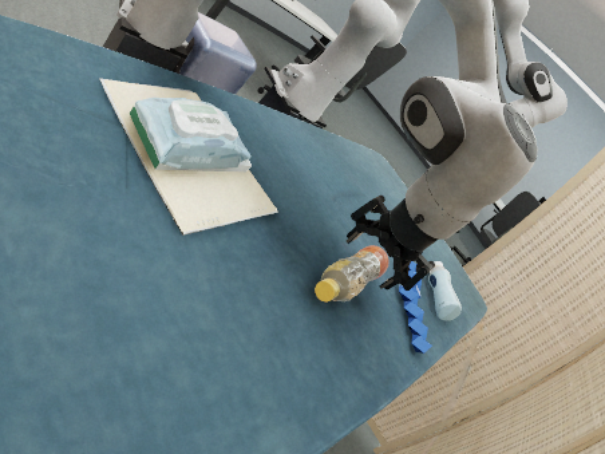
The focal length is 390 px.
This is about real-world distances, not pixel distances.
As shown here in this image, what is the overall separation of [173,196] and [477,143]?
37.4cm

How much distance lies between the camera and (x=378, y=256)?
669mm

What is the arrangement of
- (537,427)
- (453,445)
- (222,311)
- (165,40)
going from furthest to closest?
(453,445) → (537,427) → (165,40) → (222,311)

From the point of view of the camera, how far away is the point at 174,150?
1.560ft

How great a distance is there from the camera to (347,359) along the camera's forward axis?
52.9 cm

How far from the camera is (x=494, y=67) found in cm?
46.3

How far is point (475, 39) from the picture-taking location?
0.456 m

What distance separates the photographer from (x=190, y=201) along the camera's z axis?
1.640 ft

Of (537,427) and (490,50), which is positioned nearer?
(490,50)

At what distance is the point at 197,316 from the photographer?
402mm

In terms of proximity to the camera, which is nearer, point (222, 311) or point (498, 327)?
point (222, 311)

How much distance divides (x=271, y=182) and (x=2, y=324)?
51.9cm

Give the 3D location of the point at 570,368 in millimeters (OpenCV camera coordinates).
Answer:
(845, 478, 979)

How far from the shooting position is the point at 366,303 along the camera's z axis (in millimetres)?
662

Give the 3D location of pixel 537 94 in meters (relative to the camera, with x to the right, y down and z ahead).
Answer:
(0.638, -0.342, 0.869)

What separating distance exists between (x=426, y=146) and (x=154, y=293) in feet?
1.126
